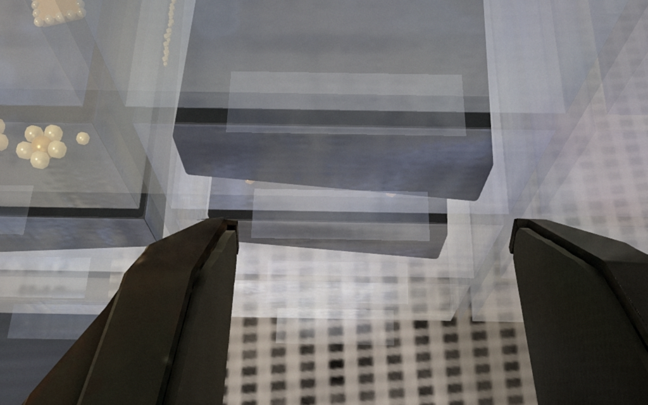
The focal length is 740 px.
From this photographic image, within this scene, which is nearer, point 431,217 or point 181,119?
point 181,119

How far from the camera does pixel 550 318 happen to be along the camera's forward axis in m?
0.09

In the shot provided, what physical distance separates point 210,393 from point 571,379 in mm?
41

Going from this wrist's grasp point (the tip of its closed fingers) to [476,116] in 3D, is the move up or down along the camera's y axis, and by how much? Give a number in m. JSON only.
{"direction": "up", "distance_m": 0.017}

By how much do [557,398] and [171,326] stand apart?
0.156 ft

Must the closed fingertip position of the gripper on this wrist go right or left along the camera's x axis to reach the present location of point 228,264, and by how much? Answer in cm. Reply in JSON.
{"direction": "left", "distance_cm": 2.1}

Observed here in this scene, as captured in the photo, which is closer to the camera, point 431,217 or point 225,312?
point 225,312

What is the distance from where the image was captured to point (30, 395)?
71 mm

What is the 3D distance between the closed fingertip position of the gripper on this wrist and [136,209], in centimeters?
5.1

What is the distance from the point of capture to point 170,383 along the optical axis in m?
0.07

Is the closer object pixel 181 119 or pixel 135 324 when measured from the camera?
pixel 135 324

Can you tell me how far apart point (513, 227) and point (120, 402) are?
6.6 centimetres

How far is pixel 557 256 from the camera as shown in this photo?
9.0 cm

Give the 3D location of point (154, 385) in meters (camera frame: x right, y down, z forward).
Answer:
(-0.015, 0.016, 0.064)

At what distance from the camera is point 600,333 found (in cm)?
7.6

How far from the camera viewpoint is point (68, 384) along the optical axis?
73 mm

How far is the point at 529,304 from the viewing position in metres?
0.10

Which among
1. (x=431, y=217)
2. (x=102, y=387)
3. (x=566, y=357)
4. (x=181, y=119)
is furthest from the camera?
(x=431, y=217)

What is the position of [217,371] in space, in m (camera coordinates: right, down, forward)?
(-0.013, 0.021, 0.090)

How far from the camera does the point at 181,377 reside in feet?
0.22

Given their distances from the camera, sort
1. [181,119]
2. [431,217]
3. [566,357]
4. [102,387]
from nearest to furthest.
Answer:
1. [102,387]
2. [566,357]
3. [181,119]
4. [431,217]

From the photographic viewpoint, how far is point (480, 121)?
10.9 centimetres

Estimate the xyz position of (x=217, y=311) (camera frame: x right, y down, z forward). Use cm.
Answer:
(-1.3, 1.3, 8.9)

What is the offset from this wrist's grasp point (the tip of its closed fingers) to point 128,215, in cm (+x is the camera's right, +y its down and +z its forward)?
(-4.5, -0.2, 2.6)

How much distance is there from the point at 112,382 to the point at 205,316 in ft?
0.06
